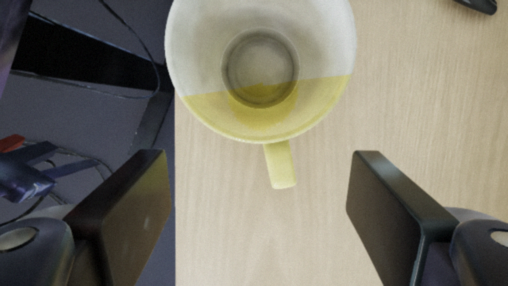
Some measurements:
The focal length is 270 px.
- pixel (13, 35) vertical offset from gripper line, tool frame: up 49 mm
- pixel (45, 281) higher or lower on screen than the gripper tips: lower
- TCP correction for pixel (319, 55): right 42 mm, up 34 mm
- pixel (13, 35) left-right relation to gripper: left
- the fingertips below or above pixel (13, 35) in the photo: below
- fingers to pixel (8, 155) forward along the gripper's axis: 229 mm
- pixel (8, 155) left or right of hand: left
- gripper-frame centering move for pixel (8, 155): left 302 mm, down 85 mm
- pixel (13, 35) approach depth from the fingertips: 182 mm
